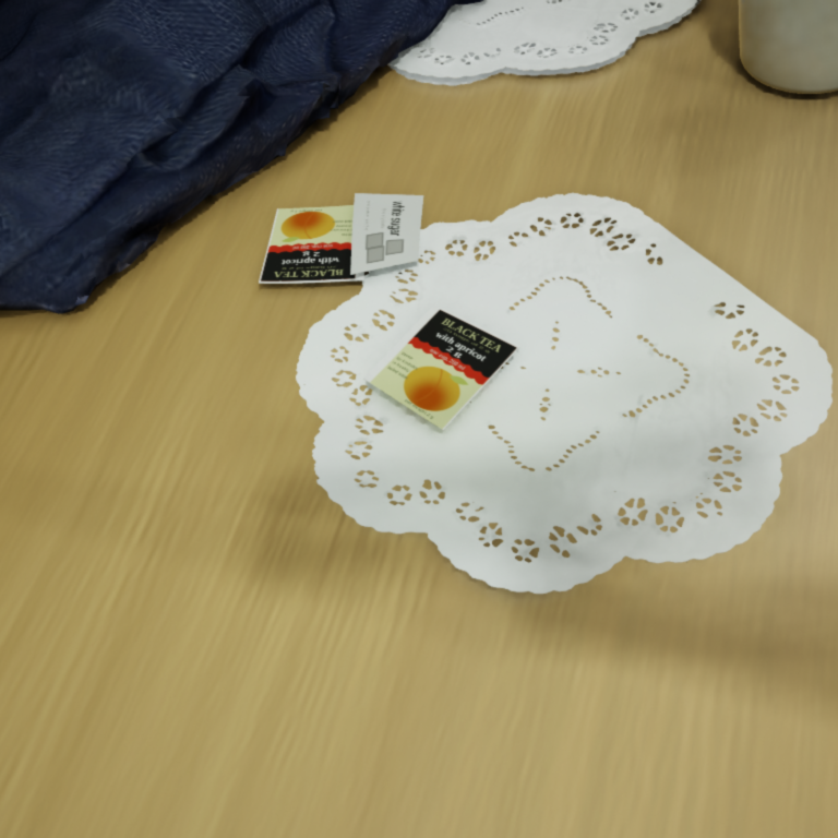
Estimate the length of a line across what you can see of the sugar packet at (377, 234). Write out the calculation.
True size ≈ 3.7 cm
Opposite edges: (352, 233), (419, 236)
Size in the image = √((419 − 352)² + (236 − 233)²) = 67 px
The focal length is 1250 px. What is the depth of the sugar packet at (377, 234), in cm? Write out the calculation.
Depth = focal length × true size / size in the image = 1250 × 3.7 / 67 = 69.0 cm
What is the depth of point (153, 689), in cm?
52.5
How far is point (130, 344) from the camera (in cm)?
66.6
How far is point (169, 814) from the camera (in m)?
0.487
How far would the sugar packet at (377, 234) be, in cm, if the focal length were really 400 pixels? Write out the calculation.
Depth = focal length × true size / size in the image = 400 × 3.7 / 67 = 22.1 cm
